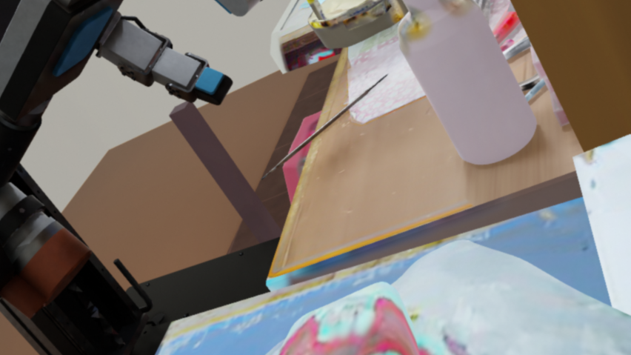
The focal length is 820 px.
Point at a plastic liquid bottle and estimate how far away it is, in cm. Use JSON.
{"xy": [468, 97], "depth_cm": 45.0}
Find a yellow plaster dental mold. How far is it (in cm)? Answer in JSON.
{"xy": [349, 15], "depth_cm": 75.6}
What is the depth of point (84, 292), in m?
1.286
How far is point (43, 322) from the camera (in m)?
1.185
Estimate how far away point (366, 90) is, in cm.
66.0
